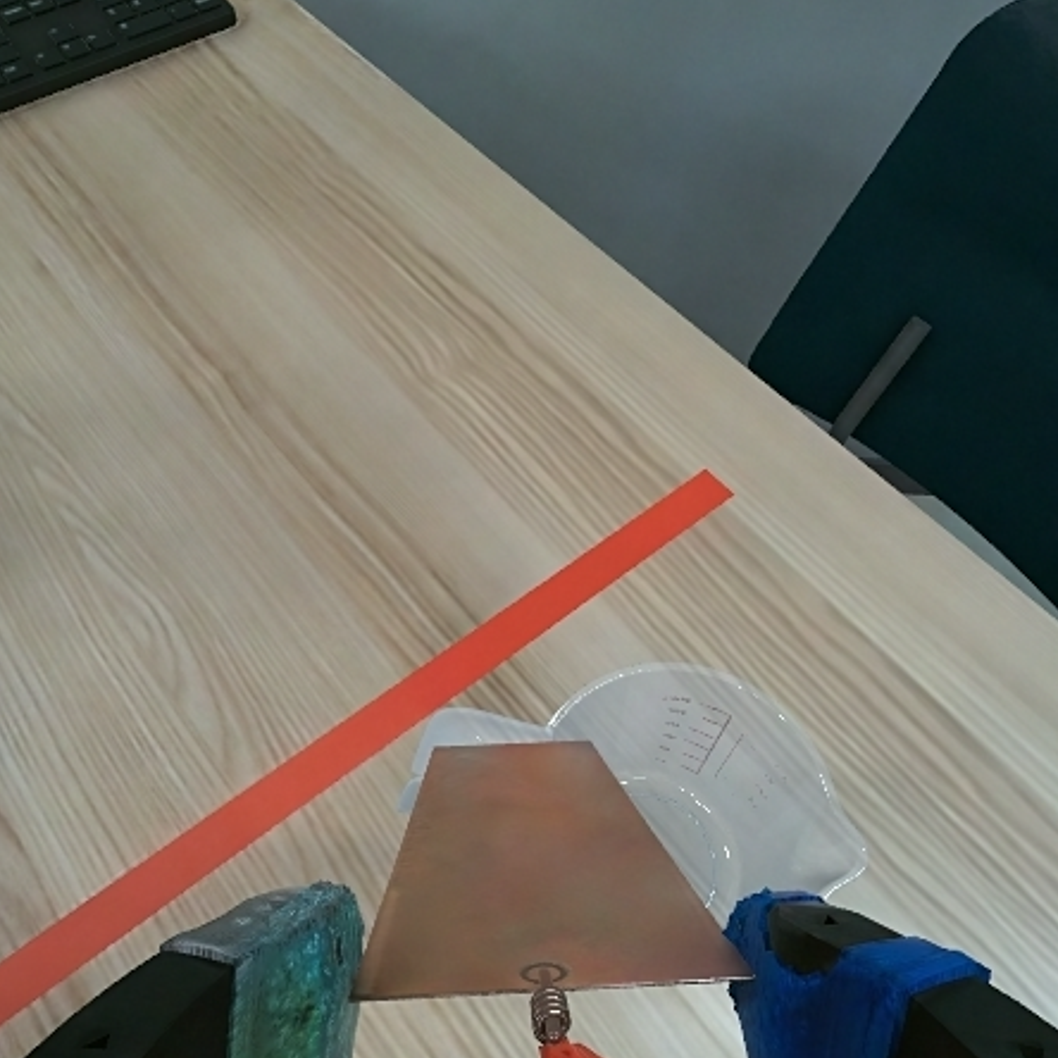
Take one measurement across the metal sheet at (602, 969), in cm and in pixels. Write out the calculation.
Actual size ≈ 4.5 cm
Opposite edges: (362, 959), (754, 976)
Size in pixels = √((754 - 362)² + (976 - 959)²) = 392 px
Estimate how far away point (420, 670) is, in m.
0.377
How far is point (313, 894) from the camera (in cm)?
9.3
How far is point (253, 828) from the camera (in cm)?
34.5
